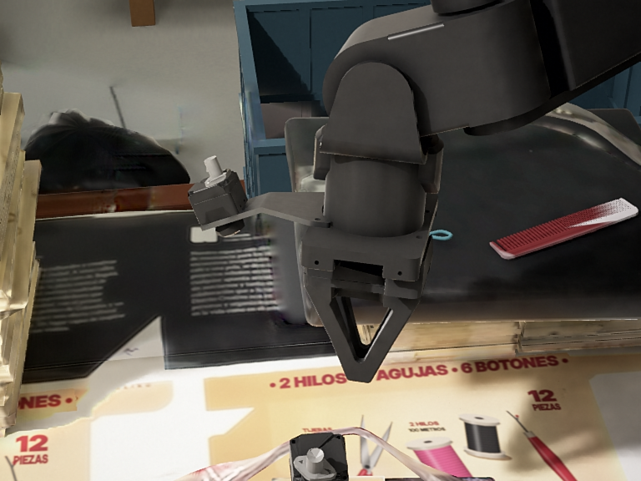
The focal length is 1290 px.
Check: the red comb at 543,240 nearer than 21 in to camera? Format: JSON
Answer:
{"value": false}
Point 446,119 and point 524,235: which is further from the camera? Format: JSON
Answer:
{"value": "point 524,235"}
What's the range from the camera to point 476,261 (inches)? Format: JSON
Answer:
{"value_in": 36.3}
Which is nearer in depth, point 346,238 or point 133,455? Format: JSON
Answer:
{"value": "point 346,238"}
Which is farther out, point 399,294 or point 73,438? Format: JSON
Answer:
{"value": "point 73,438"}
